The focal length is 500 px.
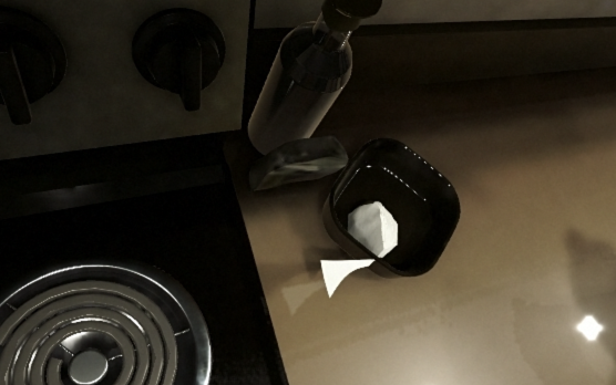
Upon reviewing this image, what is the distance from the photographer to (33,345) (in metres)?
0.401

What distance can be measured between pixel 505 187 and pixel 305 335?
32.9 cm

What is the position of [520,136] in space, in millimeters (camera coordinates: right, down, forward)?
(289, -76, 662)

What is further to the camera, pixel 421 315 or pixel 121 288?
pixel 421 315

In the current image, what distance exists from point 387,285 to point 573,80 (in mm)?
469

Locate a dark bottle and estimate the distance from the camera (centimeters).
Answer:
[294,94], 42.6 centimeters

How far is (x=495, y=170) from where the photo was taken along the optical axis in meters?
0.627

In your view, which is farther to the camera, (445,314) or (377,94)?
(377,94)

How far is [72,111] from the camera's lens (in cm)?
32.5

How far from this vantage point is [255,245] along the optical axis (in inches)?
19.51

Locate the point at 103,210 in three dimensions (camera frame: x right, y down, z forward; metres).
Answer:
(-0.185, 0.017, 0.464)

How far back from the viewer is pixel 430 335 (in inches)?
20.38

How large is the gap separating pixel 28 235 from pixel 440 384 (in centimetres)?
41.6

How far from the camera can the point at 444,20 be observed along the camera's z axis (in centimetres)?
53.6

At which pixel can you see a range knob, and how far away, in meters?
(194, 55), 0.292 meters

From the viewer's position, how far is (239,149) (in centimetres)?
52.8

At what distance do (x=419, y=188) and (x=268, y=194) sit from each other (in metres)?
0.175

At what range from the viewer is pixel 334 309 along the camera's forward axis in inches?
19.53

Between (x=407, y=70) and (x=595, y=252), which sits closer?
(x=407, y=70)

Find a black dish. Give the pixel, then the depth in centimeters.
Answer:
(419, 233), 55.1 centimeters
